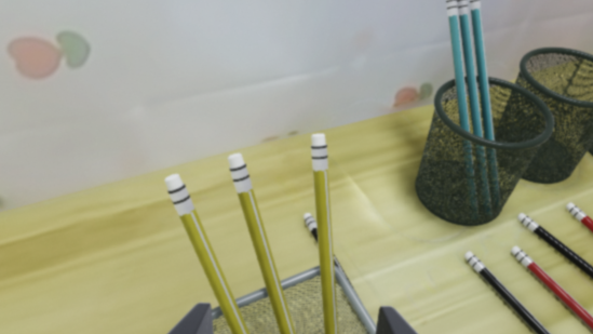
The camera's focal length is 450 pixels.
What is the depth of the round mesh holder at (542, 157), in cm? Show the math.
Physical size ~ 11.2 cm
Edge pixels: (573, 49), (573, 169)
Size in the image = 169 - 49 = 120 px
Distance = focal length * physical size / size in the image = 450 * 11.2 / 120 = 42.0 cm
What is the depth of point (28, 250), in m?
0.350
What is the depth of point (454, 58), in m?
0.357
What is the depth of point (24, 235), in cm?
36.0
